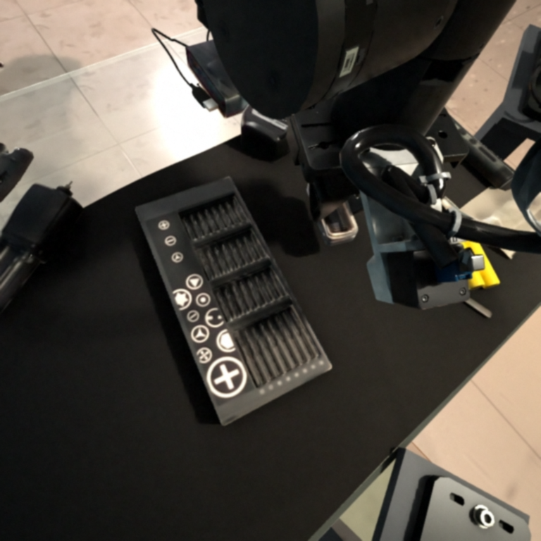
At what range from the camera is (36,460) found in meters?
0.23

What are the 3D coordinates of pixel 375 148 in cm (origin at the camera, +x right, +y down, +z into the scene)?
(5.8, -6.7, 18.4)

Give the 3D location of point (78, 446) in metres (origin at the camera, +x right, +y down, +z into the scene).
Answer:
(-0.137, 0.126, 0.238)

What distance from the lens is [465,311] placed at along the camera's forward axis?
0.31 meters

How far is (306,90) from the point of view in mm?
93

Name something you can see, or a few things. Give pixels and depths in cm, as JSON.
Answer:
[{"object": "black usb cable", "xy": [208, 101], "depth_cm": 37.5}, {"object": "grey screwdriver bit tray", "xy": [218, 256], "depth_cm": 28.4}]

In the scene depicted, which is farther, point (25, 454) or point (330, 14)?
point (25, 454)

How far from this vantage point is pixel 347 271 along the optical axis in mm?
314

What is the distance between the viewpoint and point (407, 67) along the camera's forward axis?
5.63 inches

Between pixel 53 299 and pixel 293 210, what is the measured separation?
0.23 metres

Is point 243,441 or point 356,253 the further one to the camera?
point 356,253

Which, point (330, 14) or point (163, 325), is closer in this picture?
point (330, 14)

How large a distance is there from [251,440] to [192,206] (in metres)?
0.20

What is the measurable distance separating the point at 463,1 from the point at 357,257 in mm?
219

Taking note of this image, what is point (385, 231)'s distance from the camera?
18.4cm

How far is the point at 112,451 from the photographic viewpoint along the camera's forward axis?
0.24 meters

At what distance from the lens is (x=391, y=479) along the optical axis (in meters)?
0.25

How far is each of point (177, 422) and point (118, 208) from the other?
0.20 metres
